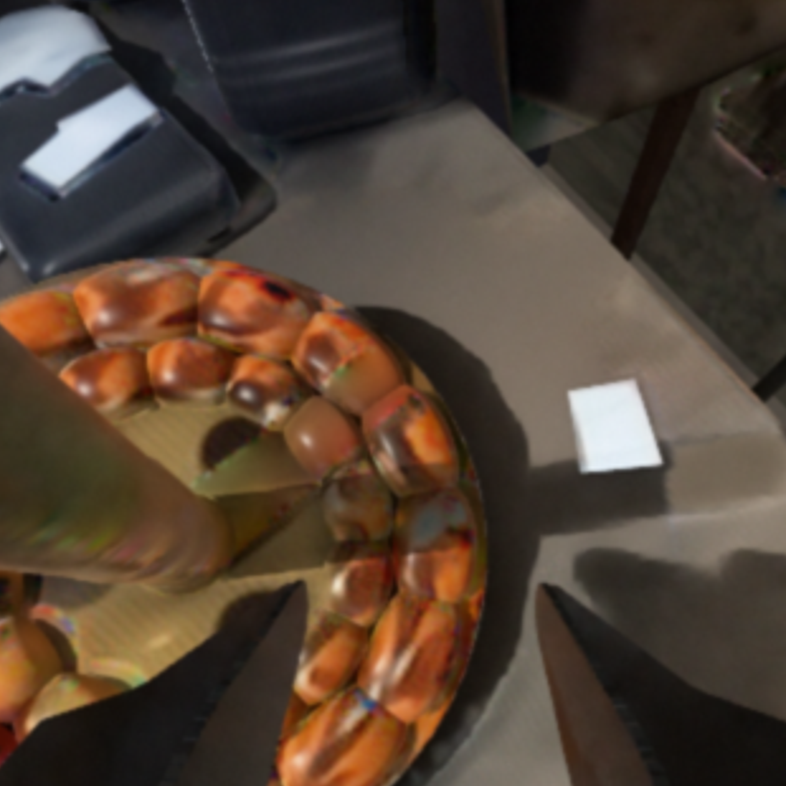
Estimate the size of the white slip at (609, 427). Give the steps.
Actual size: about 2.1 cm
Edges: (573, 433), (649, 421)
Size in pixels = sqrt((649 - 573)^2 + (433 - 421)^2) = 77 px
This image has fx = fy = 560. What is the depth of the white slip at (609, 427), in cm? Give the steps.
Distance from the camera = focal length * actual size / size in pixels = 560 * 2.1 / 77 = 15.3 cm
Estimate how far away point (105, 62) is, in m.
0.19
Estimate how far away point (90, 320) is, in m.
0.12
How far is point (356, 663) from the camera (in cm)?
11.2
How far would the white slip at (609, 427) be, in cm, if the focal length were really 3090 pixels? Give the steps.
Distance from the camera = focal length * actual size / size in pixels = 3090 * 2.1 / 77 = 84.3 cm
